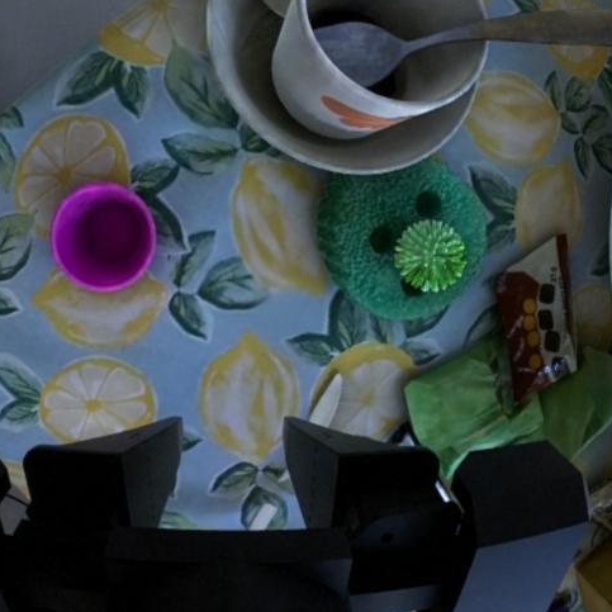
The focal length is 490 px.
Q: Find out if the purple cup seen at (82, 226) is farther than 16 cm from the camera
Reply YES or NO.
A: YES
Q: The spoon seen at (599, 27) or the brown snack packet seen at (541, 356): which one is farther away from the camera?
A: The brown snack packet, it's more distant.
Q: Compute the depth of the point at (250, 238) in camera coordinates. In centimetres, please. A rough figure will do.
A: It's roughly 29 cm from the lens.
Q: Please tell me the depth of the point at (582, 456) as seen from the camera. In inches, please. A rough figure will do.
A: 15 in or so.
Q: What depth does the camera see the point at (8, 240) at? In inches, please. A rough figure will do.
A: I'd estimate 10 in.
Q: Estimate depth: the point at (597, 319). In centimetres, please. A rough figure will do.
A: Around 36 cm.
